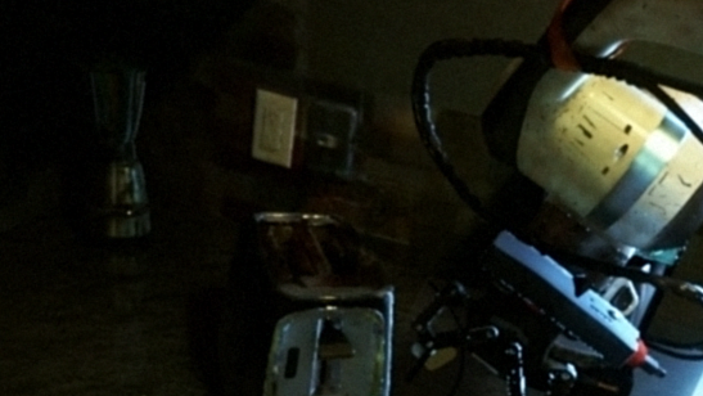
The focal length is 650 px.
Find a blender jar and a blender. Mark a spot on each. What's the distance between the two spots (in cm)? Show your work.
Blender jar: pixel (115, 112), depth: about 96.5 cm
Blender: pixel (104, 203), depth: about 102.3 cm
Gap in the image plane: about 13.6 cm
Depth gap = 102.3 - 96.5 = 5.8 cm
Distance = sqrt(gap in the image plane^2 + depth gap^2) = sqrt(13.6^2 + 5.8^2) = 14.8 cm
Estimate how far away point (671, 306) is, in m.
1.038
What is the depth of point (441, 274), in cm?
113.2
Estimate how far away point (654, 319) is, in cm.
105.4
